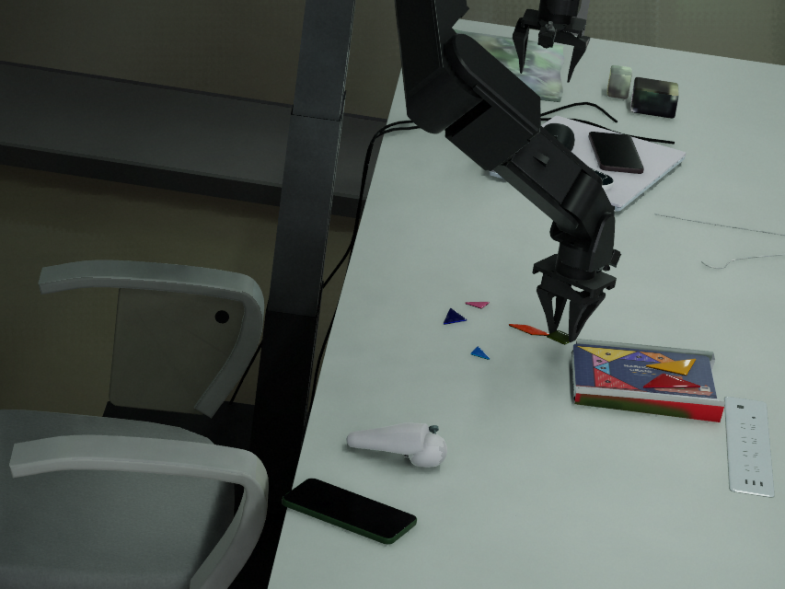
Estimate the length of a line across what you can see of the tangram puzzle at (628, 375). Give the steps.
Actual size ≈ 19.9 cm
Edge pixels: (572, 369), (715, 386)
Apparent size = sqrt((715 - 572)^2 + (386 - 369)^2) = 144 px
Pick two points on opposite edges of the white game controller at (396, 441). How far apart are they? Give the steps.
Actual size ≈ 13.0 cm
Edge pixels: (347, 435), (447, 448)
Apparent size = sqrt((447 - 347)^2 + (448 - 435)^2) = 101 px
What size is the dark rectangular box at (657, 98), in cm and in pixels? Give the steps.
Actual size ≈ 8.8 cm
Edge pixels: (631, 94), (678, 101)
Apparent size = sqrt((678 - 631)^2 + (101 - 94)^2) = 48 px
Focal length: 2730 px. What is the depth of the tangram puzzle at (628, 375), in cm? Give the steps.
Depth = focal length * actual size / apparent size = 2730 * 19.9 / 144 = 377.3 cm
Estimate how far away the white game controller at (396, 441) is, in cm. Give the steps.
Depth = focal length * actual size / apparent size = 2730 * 13.0 / 101 = 351.4 cm
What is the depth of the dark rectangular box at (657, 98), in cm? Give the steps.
Depth = focal length * actual size / apparent size = 2730 * 8.8 / 48 = 500.5 cm
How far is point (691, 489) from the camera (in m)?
3.54
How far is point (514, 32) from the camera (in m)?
4.52
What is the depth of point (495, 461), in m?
3.54
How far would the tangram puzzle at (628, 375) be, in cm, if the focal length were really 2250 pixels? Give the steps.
Depth = focal length * actual size / apparent size = 2250 * 19.9 / 144 = 310.9 cm
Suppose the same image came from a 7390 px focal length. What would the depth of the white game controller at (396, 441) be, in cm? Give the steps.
Depth = focal length * actual size / apparent size = 7390 * 13.0 / 101 = 951.2 cm
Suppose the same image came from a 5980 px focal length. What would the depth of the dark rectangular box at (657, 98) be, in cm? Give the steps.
Depth = focal length * actual size / apparent size = 5980 * 8.8 / 48 = 1096.3 cm
